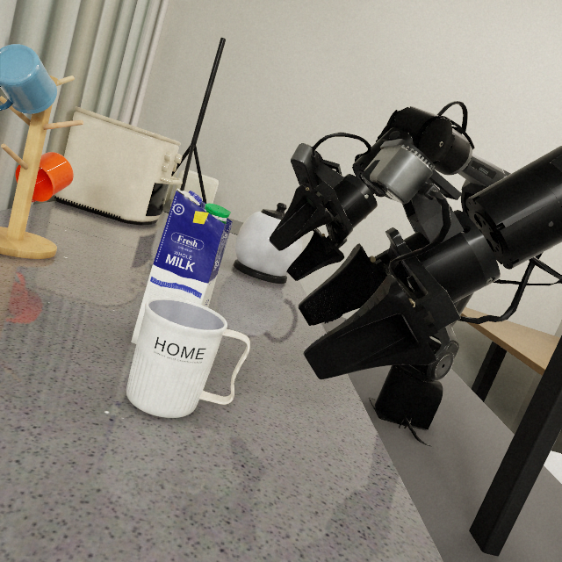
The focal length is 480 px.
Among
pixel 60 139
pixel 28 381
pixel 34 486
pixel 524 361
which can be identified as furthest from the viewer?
pixel 524 361

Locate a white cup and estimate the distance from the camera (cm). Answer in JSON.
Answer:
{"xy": [179, 357], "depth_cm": 44.5}

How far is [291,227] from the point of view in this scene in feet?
1.85

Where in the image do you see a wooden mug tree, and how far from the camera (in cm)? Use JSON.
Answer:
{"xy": [19, 238], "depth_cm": 81.3}

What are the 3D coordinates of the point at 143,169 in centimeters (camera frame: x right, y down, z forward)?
(-36.9, -30.1, 129.8)

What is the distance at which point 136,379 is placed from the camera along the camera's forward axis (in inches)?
18.17

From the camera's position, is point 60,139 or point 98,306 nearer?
point 98,306

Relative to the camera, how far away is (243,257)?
3.947 feet

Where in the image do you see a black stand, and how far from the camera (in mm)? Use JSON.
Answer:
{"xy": [193, 148], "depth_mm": 1625}

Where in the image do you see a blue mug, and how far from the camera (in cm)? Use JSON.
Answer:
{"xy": [32, 78], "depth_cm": 68.1}

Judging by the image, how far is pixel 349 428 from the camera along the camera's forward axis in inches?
22.51

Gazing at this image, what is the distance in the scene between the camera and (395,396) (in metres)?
0.82

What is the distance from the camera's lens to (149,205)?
4.465 ft

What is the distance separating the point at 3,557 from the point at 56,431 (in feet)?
0.42

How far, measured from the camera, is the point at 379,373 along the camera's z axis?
1037 mm

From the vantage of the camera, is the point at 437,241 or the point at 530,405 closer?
the point at 437,241

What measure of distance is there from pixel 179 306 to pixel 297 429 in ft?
0.61

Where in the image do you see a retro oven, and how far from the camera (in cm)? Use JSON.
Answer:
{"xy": [111, 156], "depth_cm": 127.8}

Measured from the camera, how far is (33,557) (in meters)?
0.28

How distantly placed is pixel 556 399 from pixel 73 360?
20.22 inches

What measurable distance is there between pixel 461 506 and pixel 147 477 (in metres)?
0.45

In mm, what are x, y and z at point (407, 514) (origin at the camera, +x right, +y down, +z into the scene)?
(116, 214, 444)
